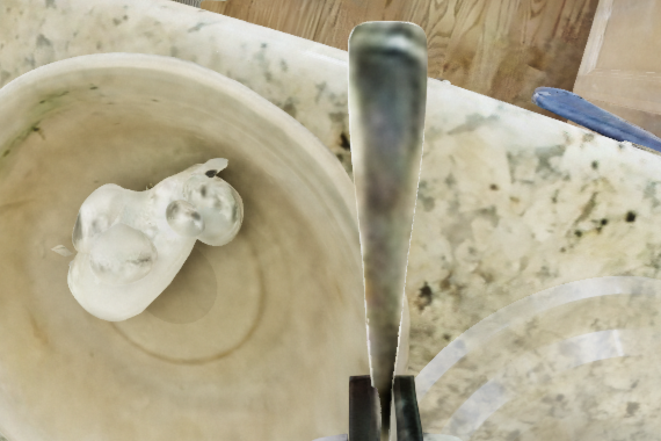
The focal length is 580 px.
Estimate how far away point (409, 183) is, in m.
0.136
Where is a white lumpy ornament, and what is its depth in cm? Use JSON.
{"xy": [205, 209], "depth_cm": 21.6}
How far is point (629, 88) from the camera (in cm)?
78.6
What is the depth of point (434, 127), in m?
0.244
